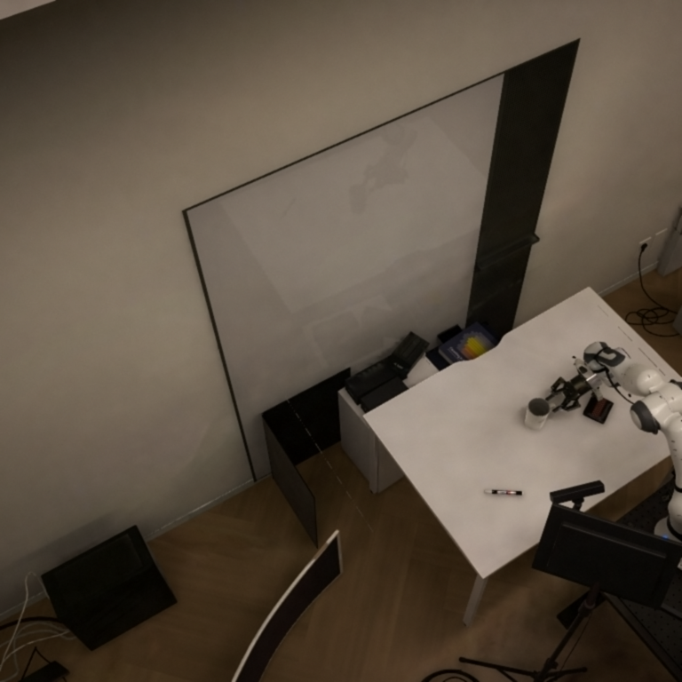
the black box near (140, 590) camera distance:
11 feet
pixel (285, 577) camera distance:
13 feet
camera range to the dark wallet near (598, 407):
11 feet
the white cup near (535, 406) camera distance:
11 feet
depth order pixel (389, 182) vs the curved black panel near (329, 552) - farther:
The curved black panel near (329, 552)
